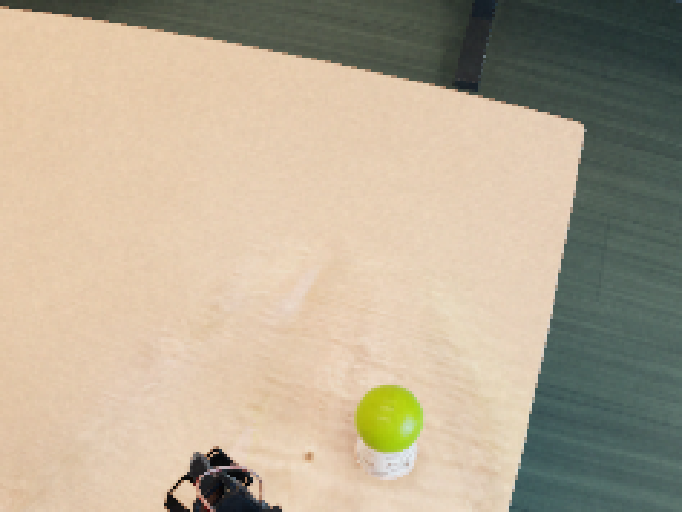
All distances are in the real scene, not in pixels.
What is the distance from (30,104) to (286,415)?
60.4 cm

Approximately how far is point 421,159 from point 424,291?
19.3 cm

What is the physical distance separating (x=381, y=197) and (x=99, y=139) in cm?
38.8

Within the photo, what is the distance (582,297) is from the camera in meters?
1.66

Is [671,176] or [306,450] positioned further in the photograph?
[671,176]

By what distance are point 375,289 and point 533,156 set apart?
28.4cm

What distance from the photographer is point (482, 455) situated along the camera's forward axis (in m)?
0.72

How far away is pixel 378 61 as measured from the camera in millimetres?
2109

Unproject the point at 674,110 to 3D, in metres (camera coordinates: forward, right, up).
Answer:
(2.002, 0.958, 0.429)

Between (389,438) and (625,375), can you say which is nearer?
(389,438)

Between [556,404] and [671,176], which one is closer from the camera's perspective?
[556,404]

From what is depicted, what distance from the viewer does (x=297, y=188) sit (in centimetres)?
91.1

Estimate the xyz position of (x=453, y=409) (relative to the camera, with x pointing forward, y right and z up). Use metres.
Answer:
(0.748, 0.113, -0.157)

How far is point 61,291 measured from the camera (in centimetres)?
83.7

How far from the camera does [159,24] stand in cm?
223.3

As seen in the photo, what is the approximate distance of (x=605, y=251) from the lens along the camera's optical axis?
5.682ft

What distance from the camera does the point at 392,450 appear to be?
25.00 inches
